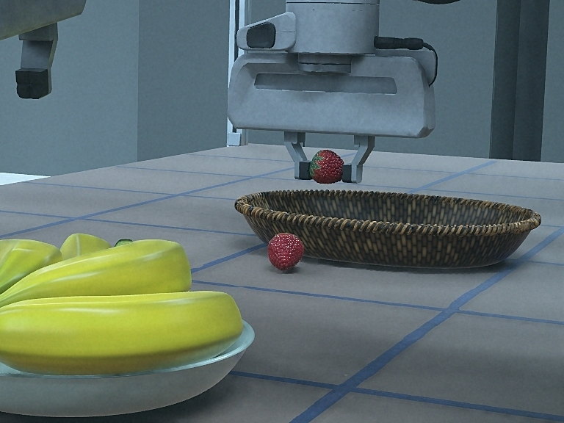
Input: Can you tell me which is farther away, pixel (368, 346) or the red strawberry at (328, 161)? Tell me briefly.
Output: The red strawberry at (328, 161), I'd say.
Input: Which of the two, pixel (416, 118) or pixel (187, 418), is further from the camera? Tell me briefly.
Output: Farther: pixel (416, 118)
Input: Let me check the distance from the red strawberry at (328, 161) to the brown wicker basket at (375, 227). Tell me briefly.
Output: Roughly 13.1 cm.
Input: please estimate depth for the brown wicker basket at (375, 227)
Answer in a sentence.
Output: It's about 109.5 cm away.
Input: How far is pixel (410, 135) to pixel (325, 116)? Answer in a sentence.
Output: I'd say 8.4 cm.
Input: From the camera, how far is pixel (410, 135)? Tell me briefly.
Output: Around 116.5 cm.
